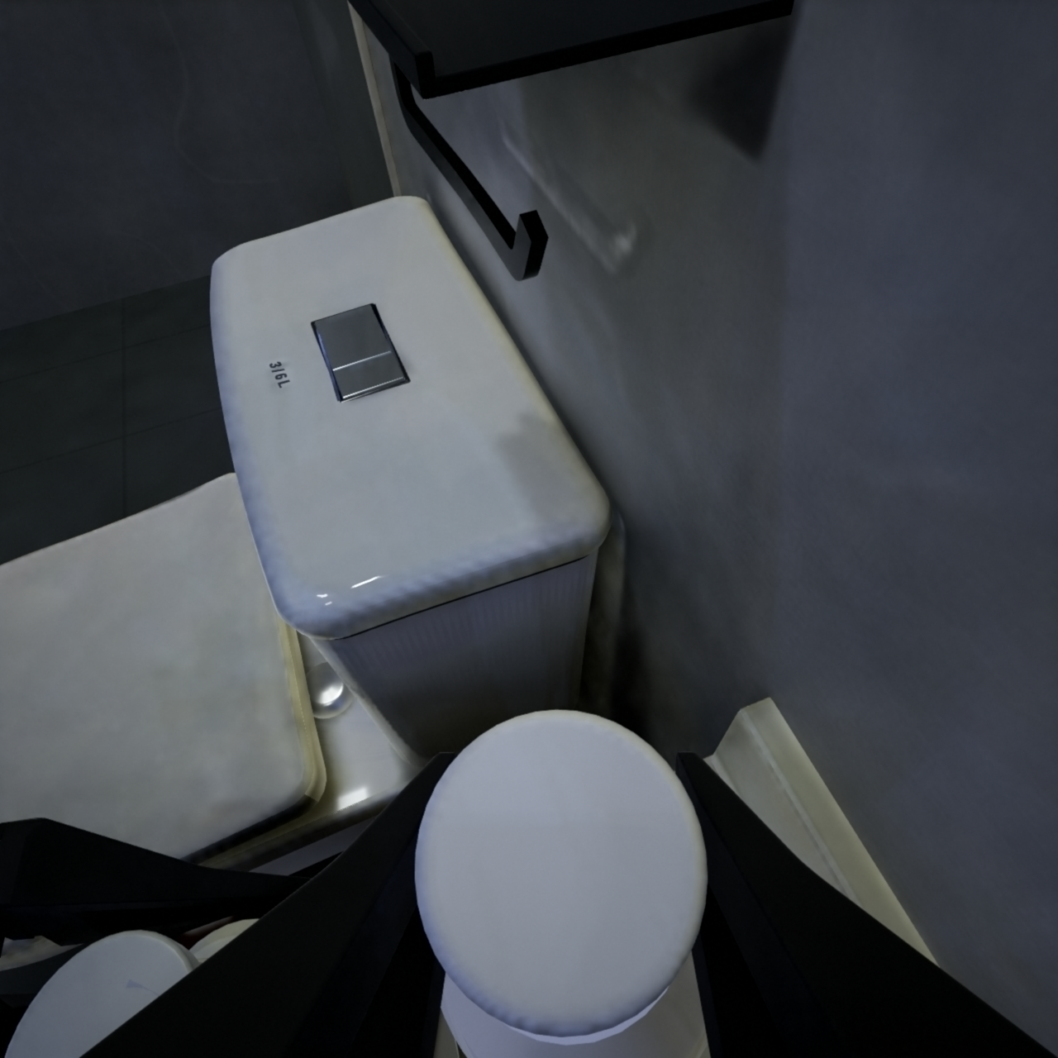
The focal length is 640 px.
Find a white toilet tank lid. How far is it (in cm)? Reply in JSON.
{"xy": [473, 494], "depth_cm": 34.2}
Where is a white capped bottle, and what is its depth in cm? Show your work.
Position in the image: (534, 856)
Edges: (414, 873), (707, 873)
Span in pixels = 707 - 414 = 293 px
True span ≈ 2.9 cm
Distance from the camera = focal length · true span / span in pixels = 640 · 2.9 / 293 = 6.3 cm
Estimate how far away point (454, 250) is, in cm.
48.8
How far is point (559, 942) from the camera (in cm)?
6.1
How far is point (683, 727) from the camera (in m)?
0.357
